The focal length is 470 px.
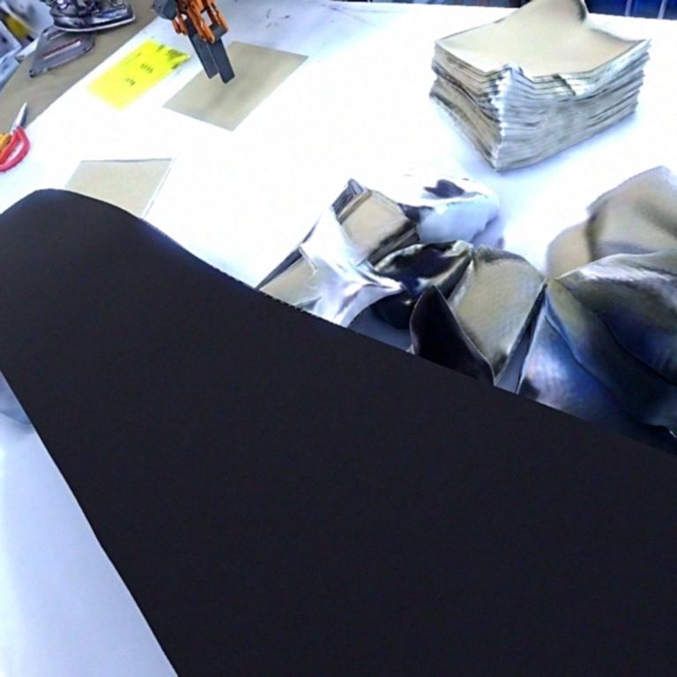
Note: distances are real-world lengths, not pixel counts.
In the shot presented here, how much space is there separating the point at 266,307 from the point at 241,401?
6.9 cm

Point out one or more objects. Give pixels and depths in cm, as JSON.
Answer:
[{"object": "metal iron rest plate", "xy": [54, 55], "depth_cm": 103.3}]

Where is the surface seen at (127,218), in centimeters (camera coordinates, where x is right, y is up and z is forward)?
(-18.4, 10.5, 40.6)

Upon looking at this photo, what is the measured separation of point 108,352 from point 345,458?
198mm

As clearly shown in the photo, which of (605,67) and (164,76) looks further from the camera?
(164,76)

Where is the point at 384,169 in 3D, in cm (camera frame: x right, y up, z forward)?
(5.9, 21.6, 59.6)

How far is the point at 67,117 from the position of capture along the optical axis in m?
0.887

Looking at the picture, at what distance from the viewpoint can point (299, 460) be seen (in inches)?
10.17

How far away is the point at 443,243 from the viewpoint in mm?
467

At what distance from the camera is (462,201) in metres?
0.456

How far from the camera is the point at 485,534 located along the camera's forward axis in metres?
0.217

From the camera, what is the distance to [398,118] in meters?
0.638

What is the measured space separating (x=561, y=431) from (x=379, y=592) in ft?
0.385

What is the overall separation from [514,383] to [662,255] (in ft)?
0.522

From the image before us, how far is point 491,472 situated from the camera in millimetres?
229

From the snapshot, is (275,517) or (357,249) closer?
(275,517)

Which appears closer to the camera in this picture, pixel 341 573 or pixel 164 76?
pixel 341 573

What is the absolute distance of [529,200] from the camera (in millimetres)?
513
